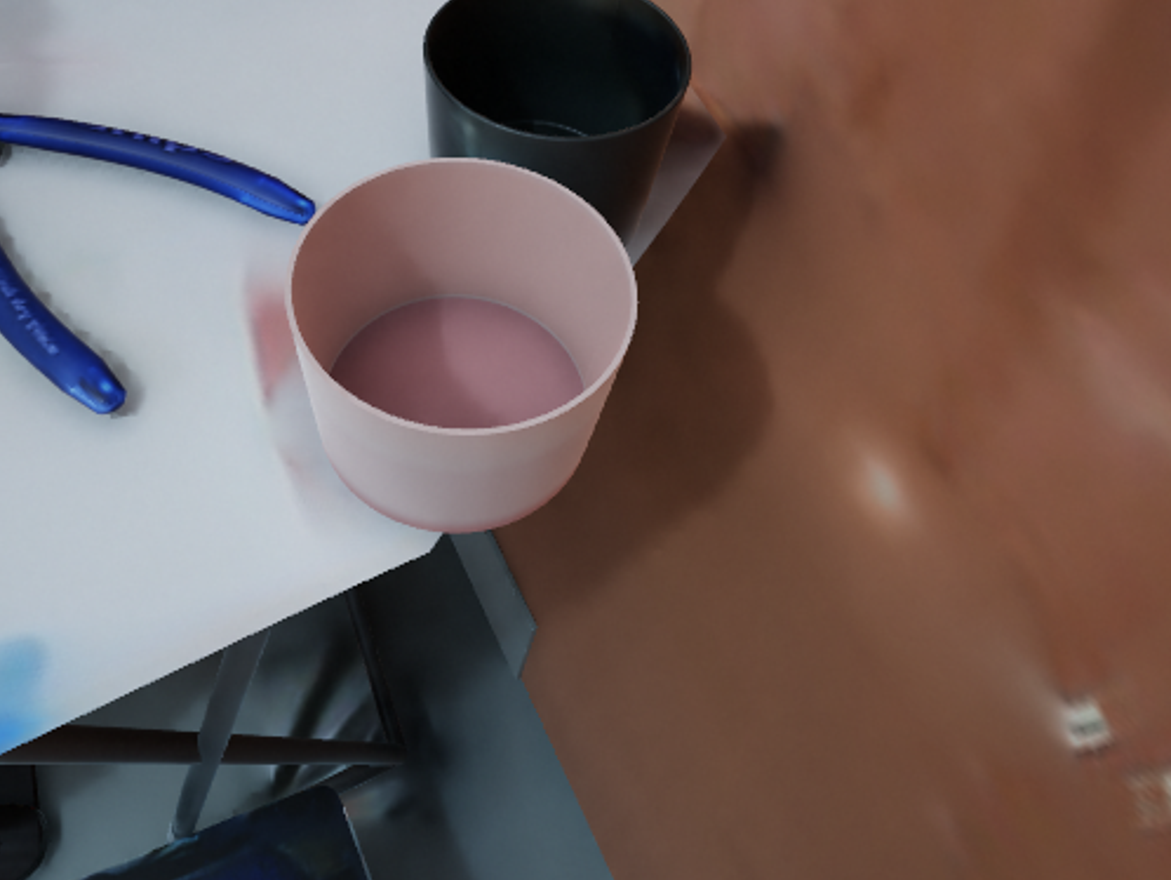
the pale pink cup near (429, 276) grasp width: 7 centimetres
